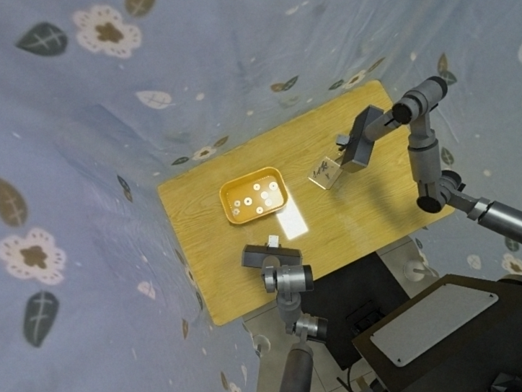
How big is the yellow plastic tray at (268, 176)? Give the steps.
Physical span ≈ 24.3 cm
Opposite edges: (223, 207), (284, 183)
Span in the image = √((284 - 223)² + (207 - 183)²) = 66 px
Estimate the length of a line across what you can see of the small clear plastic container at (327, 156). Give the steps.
Physical span ≈ 14.4 cm
Opposite edges: (316, 183), (338, 153)
Span in the image = √((338 - 316)² + (183 - 153)²) = 37 px
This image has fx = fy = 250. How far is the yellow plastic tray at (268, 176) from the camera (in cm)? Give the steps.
Depth = focal length · physical span / span in the image = 250 · 24.3 / 66 = 92.0 cm
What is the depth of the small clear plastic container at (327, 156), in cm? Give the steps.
Depth = focal length · physical span / span in the image = 250 · 14.4 / 37 = 97.3 cm
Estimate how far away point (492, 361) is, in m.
0.384
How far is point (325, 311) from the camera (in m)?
1.324
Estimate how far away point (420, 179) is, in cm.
60.5
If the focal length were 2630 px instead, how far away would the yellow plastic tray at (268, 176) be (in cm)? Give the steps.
Depth = focal length · physical span / span in the image = 2630 · 24.3 / 66 = 968.3 cm
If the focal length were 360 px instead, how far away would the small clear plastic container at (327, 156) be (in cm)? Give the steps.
Depth = focal length · physical span / span in the image = 360 · 14.4 / 37 = 140.1 cm
